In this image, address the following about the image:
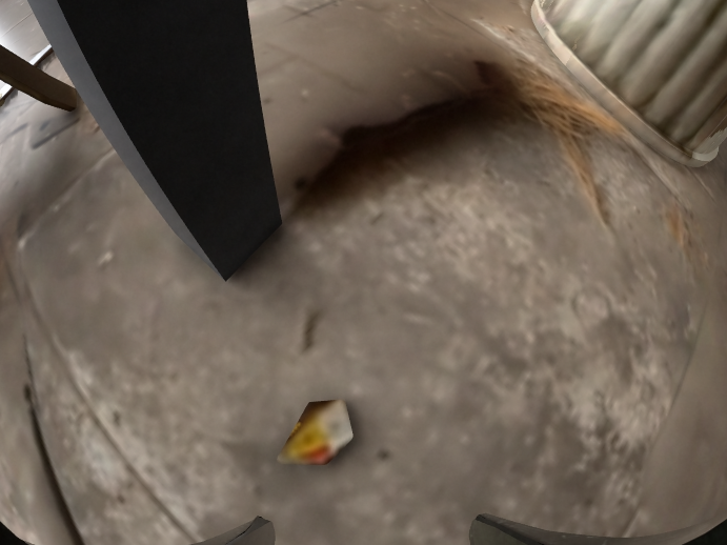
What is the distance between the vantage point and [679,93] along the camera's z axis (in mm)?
201

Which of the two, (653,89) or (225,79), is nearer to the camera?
(225,79)

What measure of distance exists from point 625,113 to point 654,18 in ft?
0.307

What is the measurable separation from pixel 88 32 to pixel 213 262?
0.113m

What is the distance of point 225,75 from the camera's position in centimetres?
8.5

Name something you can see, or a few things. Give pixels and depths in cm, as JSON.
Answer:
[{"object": "small yellow scrap", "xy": [325, 424], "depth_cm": 15.1}]

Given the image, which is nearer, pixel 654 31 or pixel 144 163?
pixel 144 163

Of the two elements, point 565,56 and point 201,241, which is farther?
point 565,56

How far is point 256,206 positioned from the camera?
151mm

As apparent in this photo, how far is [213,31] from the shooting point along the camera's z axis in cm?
7.0

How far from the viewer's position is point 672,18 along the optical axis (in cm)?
16.2

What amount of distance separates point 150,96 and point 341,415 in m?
0.140

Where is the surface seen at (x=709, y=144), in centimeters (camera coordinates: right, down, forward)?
(33.8, -12.3, 22.9)

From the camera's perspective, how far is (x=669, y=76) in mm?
197

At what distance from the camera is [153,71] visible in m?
0.065

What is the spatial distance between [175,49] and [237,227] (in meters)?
0.090

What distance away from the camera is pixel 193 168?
100 mm

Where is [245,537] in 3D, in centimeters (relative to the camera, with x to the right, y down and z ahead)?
(-3.0, 6.8, 7.3)
